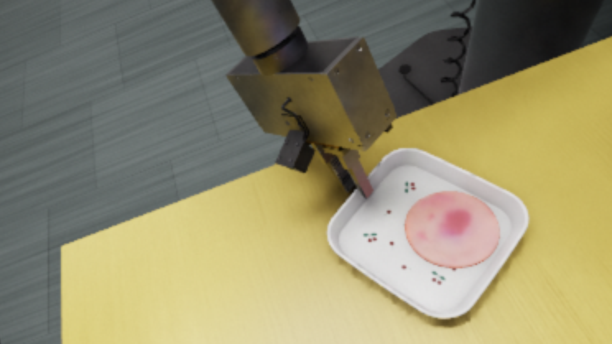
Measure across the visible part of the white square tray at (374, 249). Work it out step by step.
True size ~ 14.6 cm
Edges: (385, 289), (465, 169)
Size in the image = sqrt((465 - 385)**2 + (289 - 169)**2) = 144 px
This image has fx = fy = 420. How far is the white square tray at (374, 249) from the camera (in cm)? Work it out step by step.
Distance from the camera = focal length * true size / size in the image = 420 * 14.6 / 144 = 42.6 cm
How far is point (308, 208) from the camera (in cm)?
46.7
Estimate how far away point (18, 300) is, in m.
1.43
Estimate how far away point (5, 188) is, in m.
1.72
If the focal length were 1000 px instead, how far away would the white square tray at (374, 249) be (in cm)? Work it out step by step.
Distance from the camera = focal length * true size / size in the image = 1000 * 14.6 / 144 = 101.4 cm
